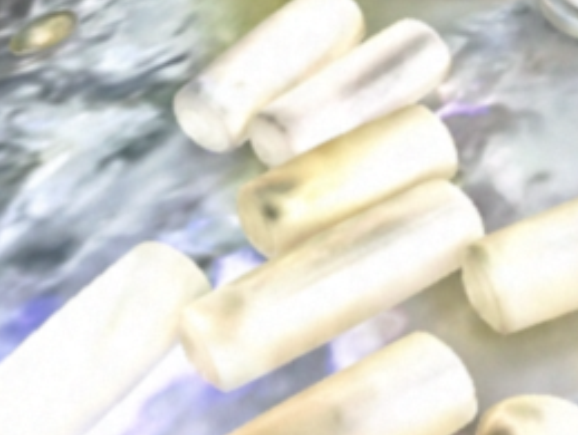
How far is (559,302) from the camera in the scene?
81.0 centimetres

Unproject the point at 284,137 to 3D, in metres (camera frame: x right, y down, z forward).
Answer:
(-0.003, -0.055, 0.965)

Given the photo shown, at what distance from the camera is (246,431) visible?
749 mm

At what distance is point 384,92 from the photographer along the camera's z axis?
995 millimetres

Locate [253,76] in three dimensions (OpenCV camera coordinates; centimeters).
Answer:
(-2.5, -10.2, 102.2)

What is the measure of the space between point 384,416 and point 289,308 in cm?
11.2

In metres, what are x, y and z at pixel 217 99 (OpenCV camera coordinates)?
(-0.051, -0.084, 1.007)

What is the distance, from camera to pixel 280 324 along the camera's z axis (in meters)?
0.825

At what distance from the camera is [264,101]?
1.022 meters

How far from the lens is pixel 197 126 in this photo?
1.017m

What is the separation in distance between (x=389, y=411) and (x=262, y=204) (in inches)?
8.10

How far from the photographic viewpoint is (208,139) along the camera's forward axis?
1.024 meters

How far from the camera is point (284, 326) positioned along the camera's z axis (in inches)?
32.51

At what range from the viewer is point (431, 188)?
0.875 m

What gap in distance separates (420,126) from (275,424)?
270 mm
